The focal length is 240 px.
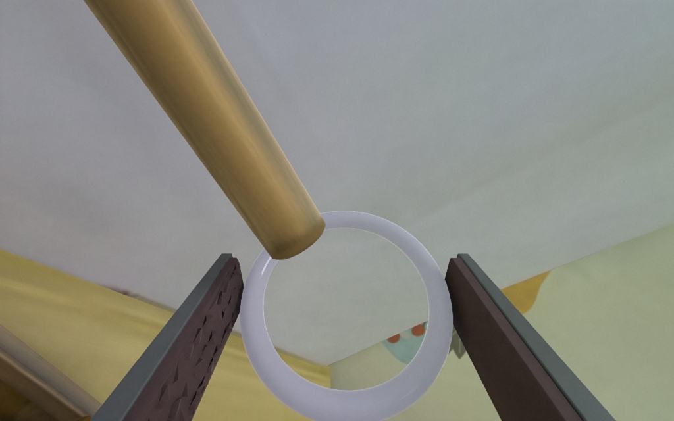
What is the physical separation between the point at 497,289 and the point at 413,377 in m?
0.03

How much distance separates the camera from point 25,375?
137 mm

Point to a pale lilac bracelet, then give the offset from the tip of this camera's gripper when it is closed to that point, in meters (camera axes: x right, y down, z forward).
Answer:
(388, 403), offset (0.010, 0.025, -0.025)

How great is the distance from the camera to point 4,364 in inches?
5.32

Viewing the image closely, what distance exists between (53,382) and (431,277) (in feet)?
0.73

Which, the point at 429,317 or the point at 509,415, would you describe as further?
the point at 429,317

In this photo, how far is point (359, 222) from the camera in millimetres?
102

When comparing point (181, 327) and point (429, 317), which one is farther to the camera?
point (429, 317)

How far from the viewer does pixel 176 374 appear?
5.0cm

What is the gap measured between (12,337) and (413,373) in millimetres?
218

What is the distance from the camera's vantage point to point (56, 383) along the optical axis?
141 millimetres

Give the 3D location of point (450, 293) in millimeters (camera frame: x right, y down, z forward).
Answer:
(39, 28, 80)

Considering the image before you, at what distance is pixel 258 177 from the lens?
0.169ft

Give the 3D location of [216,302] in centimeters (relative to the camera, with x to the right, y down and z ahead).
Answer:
(-3.4, 2.6, 6.7)

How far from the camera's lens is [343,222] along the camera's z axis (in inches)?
4.04

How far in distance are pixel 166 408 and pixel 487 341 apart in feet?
0.24

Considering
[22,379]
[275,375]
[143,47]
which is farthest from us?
[22,379]

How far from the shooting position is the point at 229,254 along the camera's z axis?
0.08 m

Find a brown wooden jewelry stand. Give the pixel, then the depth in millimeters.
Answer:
(253, 167), 51 millimeters
